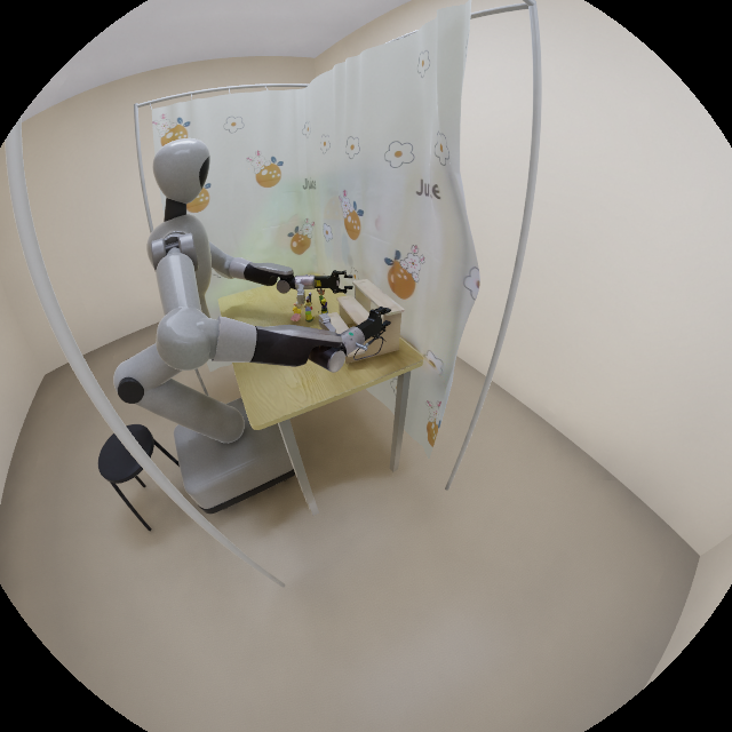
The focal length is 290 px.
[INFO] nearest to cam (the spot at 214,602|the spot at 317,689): the spot at 317,689
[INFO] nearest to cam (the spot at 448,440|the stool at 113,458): the stool at 113,458
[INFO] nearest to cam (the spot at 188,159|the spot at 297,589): the spot at 188,159
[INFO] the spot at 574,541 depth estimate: 40.1 inches
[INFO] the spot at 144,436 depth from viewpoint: 40.5 inches
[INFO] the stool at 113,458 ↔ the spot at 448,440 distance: 68.2 inches
